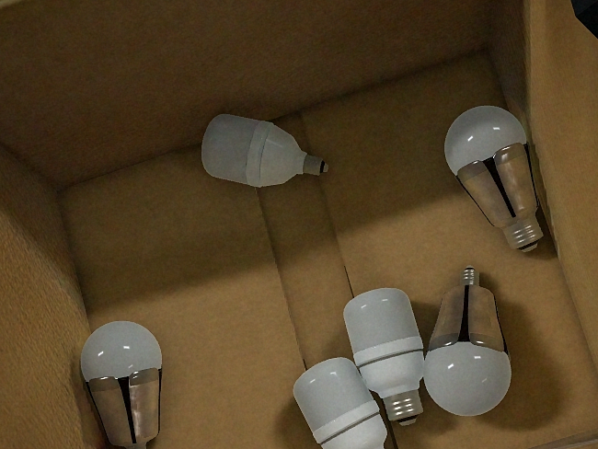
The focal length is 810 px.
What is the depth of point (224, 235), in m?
0.639
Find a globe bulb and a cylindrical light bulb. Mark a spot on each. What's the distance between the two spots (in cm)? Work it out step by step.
Globe bulb: pixel (109, 373), depth ≈ 57.1 cm
Cylindrical light bulb: pixel (349, 444), depth ≈ 54.9 cm
Difference across the image ≈ 17.5 cm
Depth difference = 57.1 − 54.9 = 2.2 cm
Total distance = √(difference across the image² + depth difference²) = √(17.5² + 2.2²) = 17.6 cm
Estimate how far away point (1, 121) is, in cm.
54.2
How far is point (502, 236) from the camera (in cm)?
61.0
